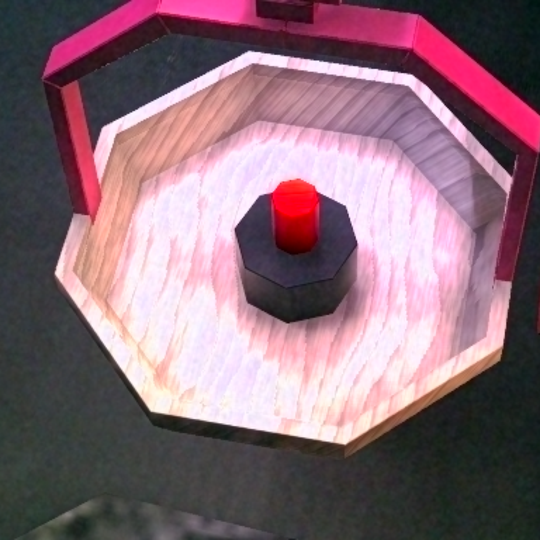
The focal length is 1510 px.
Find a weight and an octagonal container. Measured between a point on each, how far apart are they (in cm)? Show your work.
Weight: at (286, 276), depth ≈ 30.6 cm
Octagonal container: at (277, 391), depth ≈ 30.9 cm
Gap across the image ≈ 2.4 cm
Depth gap = 30.9 − 30.6 = 0.3 cm
Distance = √(gap across the image² + depth gap²) = √(2.4² + 0.3²) = 2.4 cm
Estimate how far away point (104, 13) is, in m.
0.512
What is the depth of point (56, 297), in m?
0.452
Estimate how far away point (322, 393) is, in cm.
30.8
